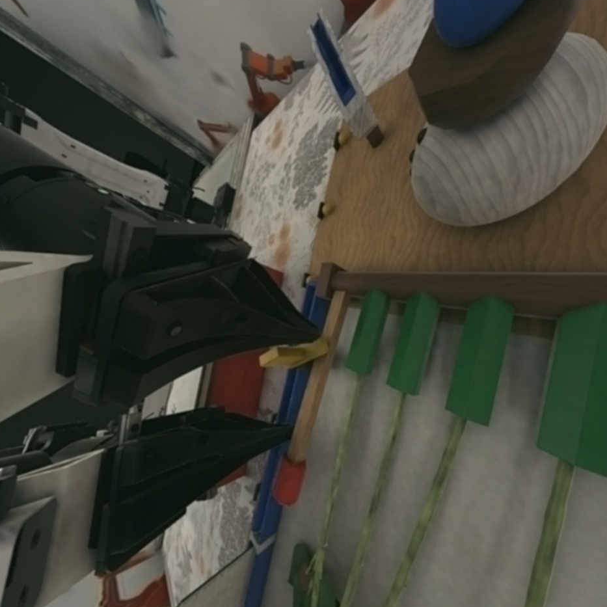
1. Distance of point (566, 229) from the lens, in centimetres?
11.3
2. Is it point (536, 304) or point (59, 349) that's farther from the camera?
point (536, 304)
3. Could you check which is nearer to the camera, point (332, 455) or point (15, 507)?
point (15, 507)
4. How far off is point (434, 532) from point (59, 349), in centimetres?
23.3
5. Give me the range from the camera to point (466, 297). In centimetres, please.
11.4
6. Depth estimate for point (434, 532), please. In centimetres, please.
12.3
